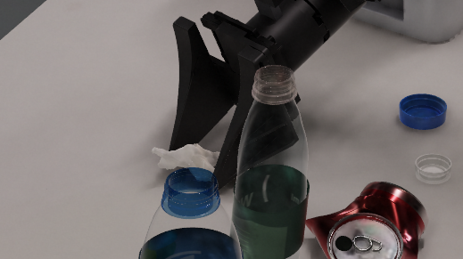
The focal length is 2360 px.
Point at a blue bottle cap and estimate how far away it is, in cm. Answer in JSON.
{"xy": [430, 105], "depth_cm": 204.3}
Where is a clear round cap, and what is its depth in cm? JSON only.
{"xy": [427, 172], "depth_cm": 193.5}
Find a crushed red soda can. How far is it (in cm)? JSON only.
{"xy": [373, 230], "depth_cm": 179.6}
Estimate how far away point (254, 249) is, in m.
1.787
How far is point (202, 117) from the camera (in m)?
1.967
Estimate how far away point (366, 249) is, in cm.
178.3
